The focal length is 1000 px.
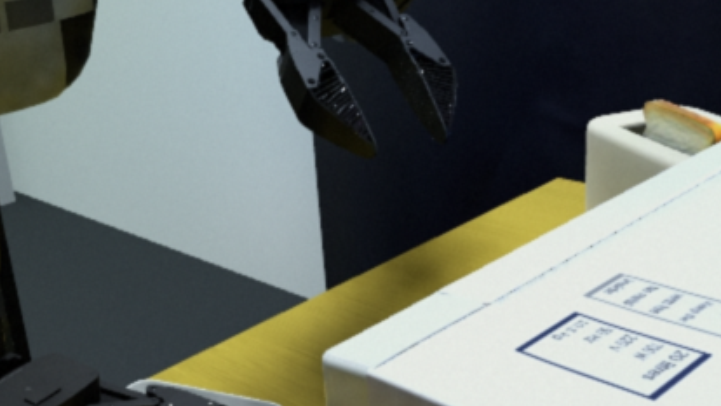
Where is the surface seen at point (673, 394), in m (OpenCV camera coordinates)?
(0.118, 0.073, 0.388)

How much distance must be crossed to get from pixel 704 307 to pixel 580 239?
100 mm

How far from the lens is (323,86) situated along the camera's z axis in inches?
24.13

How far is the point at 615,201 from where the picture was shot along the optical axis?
1.946ft

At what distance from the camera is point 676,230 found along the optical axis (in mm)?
541

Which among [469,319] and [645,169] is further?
[645,169]

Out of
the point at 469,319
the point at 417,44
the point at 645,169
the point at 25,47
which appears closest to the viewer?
the point at 469,319

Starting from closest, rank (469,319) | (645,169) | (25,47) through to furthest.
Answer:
1. (469,319)
2. (25,47)
3. (645,169)

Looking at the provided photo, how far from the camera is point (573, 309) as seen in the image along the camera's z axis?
461mm

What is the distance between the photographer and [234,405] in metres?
0.812

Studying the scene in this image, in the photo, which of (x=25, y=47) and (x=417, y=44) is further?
(x=25, y=47)

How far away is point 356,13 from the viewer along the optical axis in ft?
2.200

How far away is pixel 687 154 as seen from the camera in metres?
0.951

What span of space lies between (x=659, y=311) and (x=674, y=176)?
19.2cm

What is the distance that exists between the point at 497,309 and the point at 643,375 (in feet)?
0.272

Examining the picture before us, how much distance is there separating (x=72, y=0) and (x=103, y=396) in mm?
384

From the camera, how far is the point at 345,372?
0.432m

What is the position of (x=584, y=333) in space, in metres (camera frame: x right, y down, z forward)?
(0.096, 0.057, 0.439)

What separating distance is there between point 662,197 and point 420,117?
156mm

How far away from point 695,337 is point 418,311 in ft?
0.395

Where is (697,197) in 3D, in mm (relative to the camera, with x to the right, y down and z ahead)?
(192, -3, 586)

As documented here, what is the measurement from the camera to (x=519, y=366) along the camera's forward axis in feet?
1.363

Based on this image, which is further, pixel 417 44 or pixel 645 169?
pixel 645 169
